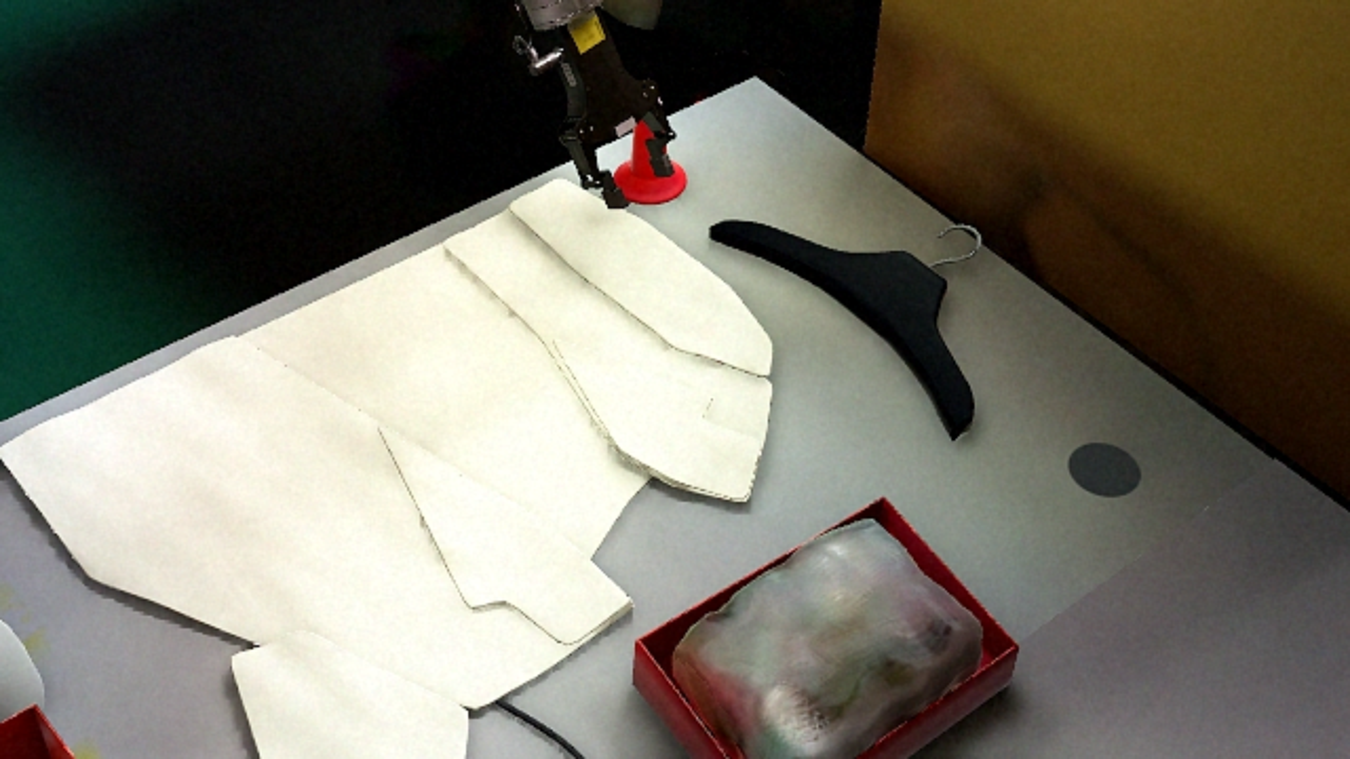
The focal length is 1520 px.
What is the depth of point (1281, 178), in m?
1.07
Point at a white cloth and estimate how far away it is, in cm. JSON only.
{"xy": [444, 585], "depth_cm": 106.1}
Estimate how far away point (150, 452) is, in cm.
114.5
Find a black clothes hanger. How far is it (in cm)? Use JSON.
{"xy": [893, 304], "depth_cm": 125.5}
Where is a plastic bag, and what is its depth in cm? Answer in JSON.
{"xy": [792, 690], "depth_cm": 93.3}
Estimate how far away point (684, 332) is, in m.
1.23
